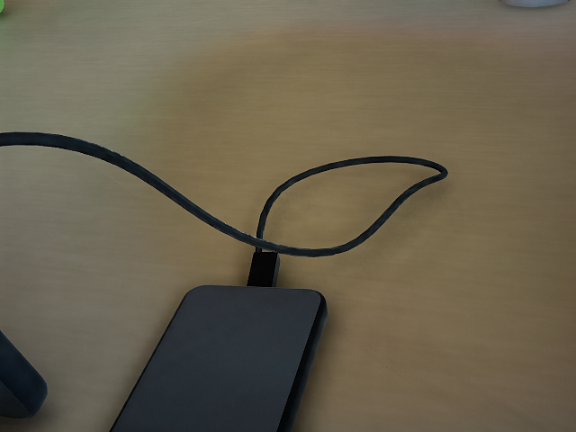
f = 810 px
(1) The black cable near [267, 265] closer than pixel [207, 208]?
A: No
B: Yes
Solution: B
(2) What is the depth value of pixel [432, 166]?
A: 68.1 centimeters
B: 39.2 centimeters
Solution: B
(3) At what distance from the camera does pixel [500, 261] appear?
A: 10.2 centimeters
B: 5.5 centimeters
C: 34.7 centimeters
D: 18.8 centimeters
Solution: C
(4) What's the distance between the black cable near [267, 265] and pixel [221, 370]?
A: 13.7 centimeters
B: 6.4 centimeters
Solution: B
